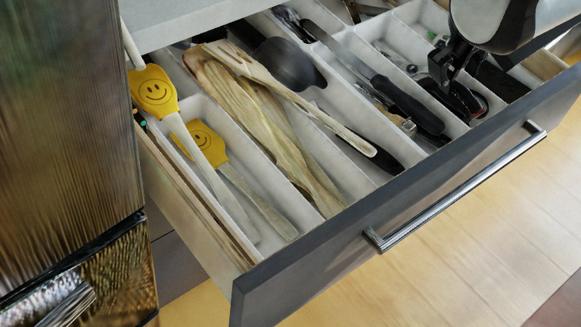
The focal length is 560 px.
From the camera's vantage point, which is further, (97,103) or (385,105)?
(385,105)

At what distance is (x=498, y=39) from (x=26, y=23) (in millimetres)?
410

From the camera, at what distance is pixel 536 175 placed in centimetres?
186.5

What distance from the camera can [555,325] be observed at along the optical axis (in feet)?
2.28

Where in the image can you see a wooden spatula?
[263,126]

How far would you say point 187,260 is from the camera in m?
1.24

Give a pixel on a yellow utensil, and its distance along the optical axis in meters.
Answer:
(165,106), 0.759 meters

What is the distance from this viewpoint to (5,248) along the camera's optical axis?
17.98 inches

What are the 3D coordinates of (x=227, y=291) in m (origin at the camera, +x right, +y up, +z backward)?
(-0.074, -0.149, -0.655)

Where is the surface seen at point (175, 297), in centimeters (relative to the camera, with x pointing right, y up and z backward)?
(-27.3, -32.0, -133.8)

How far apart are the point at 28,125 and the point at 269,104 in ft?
1.45

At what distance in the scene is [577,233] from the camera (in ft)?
5.69

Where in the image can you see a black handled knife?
[406, 105]

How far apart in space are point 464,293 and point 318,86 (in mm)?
956

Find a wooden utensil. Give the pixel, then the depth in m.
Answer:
[237,60], 0.823 m

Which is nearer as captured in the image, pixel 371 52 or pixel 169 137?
pixel 169 137

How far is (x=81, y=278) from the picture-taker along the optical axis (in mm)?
567

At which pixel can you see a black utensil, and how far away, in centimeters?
(281, 68), 84.2 centimeters

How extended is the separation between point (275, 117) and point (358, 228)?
23.5cm

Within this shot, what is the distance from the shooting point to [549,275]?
5.335ft

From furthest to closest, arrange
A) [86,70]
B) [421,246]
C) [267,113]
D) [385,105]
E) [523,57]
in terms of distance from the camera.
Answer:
[421,246] > [385,105] > [267,113] > [523,57] > [86,70]

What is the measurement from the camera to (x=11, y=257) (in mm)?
469
